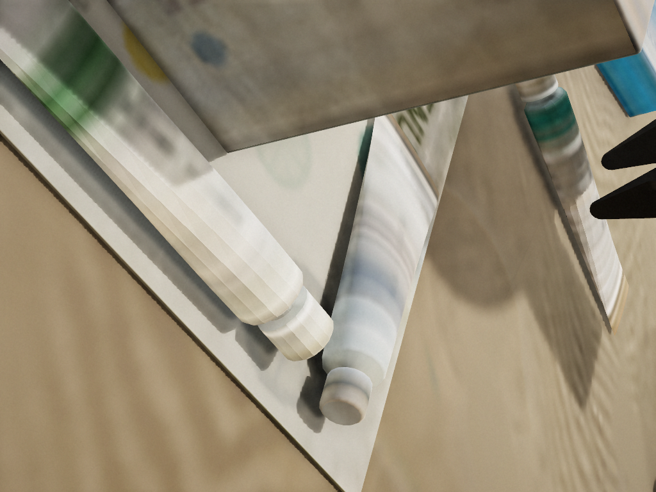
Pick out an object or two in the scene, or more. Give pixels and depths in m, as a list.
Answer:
- white tube (610, 286): 0.415 m
- thin tube (55, 49): 0.169 m

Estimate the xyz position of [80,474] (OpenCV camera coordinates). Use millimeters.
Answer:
(-44, 40, 167)

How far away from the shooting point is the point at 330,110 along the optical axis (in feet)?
0.638

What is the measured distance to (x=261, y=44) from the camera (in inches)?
7.39

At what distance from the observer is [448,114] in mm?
321

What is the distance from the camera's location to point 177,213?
183mm

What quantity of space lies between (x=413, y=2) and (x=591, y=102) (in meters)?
0.320

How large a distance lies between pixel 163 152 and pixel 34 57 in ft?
0.097

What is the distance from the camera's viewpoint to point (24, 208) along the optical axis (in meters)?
0.169

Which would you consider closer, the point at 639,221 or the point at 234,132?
the point at 234,132

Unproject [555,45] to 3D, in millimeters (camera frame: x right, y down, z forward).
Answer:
(39, -34, 163)

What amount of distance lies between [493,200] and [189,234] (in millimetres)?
179

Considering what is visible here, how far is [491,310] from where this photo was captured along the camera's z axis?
0.322 meters

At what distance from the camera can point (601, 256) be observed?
1.331 feet

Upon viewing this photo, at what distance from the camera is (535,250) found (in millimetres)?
366

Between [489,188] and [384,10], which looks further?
[489,188]

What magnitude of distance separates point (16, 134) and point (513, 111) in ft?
0.808
